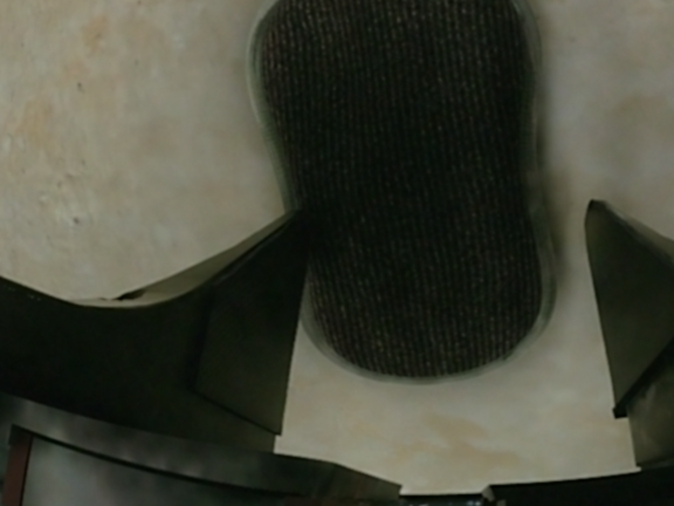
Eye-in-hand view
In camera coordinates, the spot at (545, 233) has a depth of 154 mm.
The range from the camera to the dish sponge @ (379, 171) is 147 mm.
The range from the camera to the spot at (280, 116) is 148 mm.
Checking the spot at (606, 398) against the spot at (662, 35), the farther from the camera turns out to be the spot at (606, 398).
